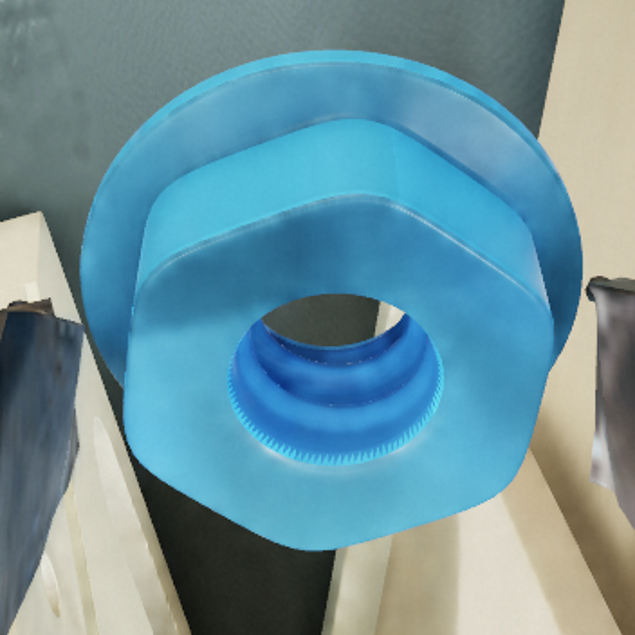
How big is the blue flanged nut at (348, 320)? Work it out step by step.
Real span ≈ 3.2 cm
Opposite edges: (261, 59), (417, 526)
Apparent span = sqrt((417 - 261)^2 + (526 - 59)^2) = 492 px
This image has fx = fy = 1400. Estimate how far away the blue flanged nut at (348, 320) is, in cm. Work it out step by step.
Distance from the camera = focal length * real span / apparent span = 1400 * 3.2 / 492 = 9.1 cm
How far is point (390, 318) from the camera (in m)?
0.236
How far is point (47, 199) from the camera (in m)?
0.230
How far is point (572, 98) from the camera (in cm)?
21.2
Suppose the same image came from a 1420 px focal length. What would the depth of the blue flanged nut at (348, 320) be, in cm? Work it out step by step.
Distance from the camera = focal length * real span / apparent span = 1420 * 3.2 / 492 = 9.2 cm
